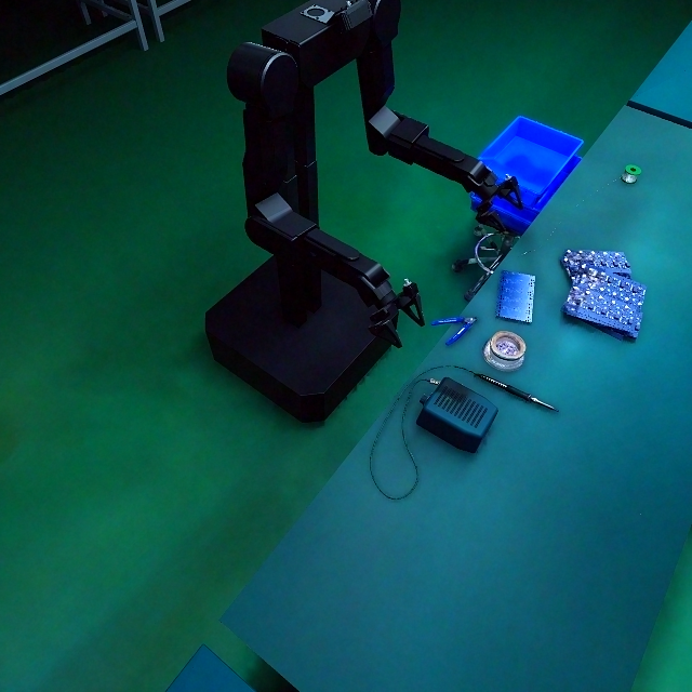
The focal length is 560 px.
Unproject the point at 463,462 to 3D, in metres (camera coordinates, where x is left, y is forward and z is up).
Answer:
(-0.289, 1.387, -0.287)

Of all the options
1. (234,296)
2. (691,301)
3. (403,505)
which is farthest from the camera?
(234,296)

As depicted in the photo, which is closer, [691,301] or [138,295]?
[691,301]

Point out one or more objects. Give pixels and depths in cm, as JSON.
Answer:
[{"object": "teal box", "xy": [454, 403], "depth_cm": 137.8}, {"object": "blue circuit board", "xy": [518, 297], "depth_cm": 168.7}, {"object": "stool", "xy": [478, 231], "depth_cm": 287.1}]

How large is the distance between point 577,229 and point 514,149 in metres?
0.595

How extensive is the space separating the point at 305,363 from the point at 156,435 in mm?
662

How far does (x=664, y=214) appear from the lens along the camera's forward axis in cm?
193.1

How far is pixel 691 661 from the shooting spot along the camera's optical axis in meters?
1.783

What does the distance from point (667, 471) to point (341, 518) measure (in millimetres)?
811

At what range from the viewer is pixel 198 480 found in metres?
2.097

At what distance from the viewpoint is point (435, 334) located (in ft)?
8.244

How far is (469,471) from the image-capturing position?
4.502 feet

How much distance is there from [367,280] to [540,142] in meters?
1.410

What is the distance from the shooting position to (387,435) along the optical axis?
1.425 meters

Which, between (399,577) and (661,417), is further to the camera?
(661,417)

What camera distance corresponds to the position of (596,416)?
1.468 meters

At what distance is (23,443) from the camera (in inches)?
85.39

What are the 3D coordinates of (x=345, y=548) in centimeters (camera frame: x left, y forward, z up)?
(0.1, 126.1, -45.5)
